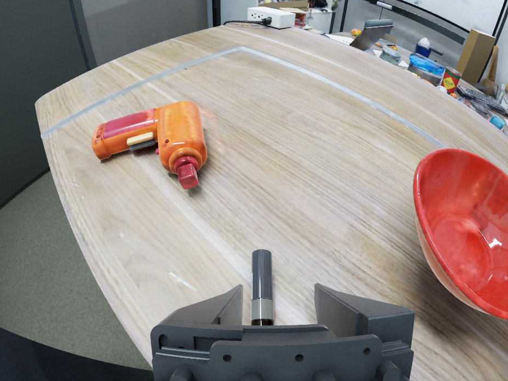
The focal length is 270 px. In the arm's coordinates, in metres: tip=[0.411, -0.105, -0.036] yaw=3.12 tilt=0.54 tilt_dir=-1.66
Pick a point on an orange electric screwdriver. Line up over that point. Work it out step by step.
Orange electric screwdriver: pixel (179, 142)
Where the gripper would land: (273, 309)
Error right in the image ≈ -0.094 m
Error up in the image ≈ 0.150 m
Image right, in the arm's axes = (cos(yaw), sin(yaw)) = (cos(3.12), sin(3.12)) = (-1.000, 0.022)
Image up, in the arm's axes = (-sin(yaw), cos(yaw)) = (-0.022, -1.000)
Move = error right × image right + error up × image up = -0.094 × (-1.000, 0.022) + 0.150 × (-0.022, -1.000) = (0.091, -0.152) m
New position = tip + move = (0.411, -0.105) + (0.091, -0.152) = (0.502, -0.257) m
Distance to move = √(0.091² + (-0.152)²) = 0.177 m
Lined up before moving (within 0.02 m)? 0.177 ≥ 0.02, so no
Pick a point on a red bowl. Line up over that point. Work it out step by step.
Red bowl: pixel (466, 214)
Where the gripper would land: (273, 309)
Error right in the image ≈ 0.196 m
Error up in the image ≈ 0.069 m
Image right, in the arm's axes = (cos(yaw), sin(yaw)) = (cos(3.12), sin(3.12)) = (-1.000, 0.022)
Image up, in the arm's axes = (-sin(yaw), cos(yaw)) = (-0.022, -1.000)
Move = error right × image right + error up × image up = 0.196 × (-1.000, 0.022) + 0.069 × (-0.022, -1.000) = (-0.198, -0.065) m
New position = tip + move = (0.411, -0.105) + (-0.198, -0.065) = (0.213, -0.170) m
Distance to move = √((-0.198)² + (-0.065)²) = 0.208 m
Lined up before moving (within 0.02 m)? 0.208 ≥ 0.02, so no
